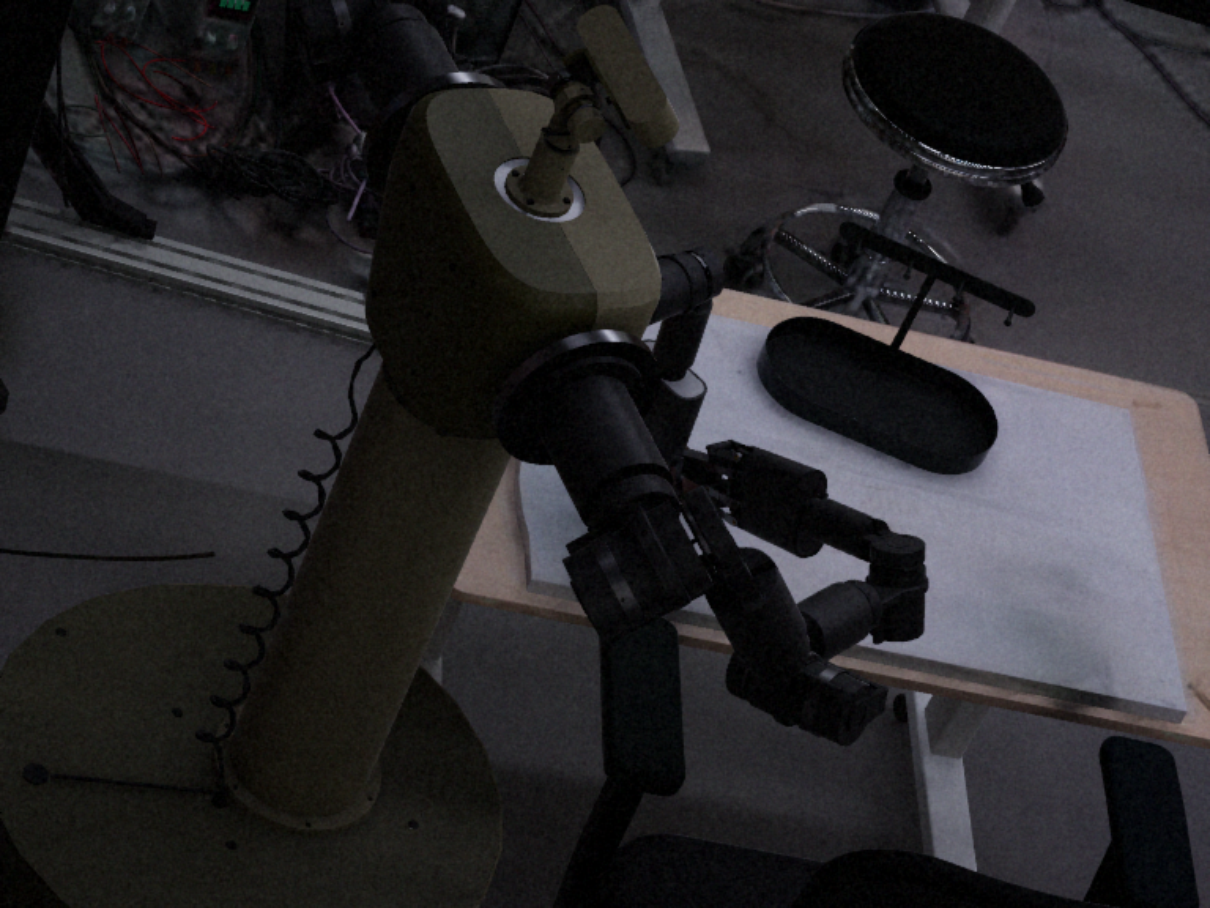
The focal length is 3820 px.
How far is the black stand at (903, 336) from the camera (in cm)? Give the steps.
True size ~ 23.1 cm
Endpoints: (857, 441), (937, 260)
Size in the image = sqrt((937 - 857)**2 + (441 - 260)**2) = 198 px
Distance = focal length * true size / size in the image = 3820 * 23.1 / 198 = 445.7 cm
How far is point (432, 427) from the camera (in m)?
3.770
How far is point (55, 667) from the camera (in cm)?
420.9
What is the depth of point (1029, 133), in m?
5.258
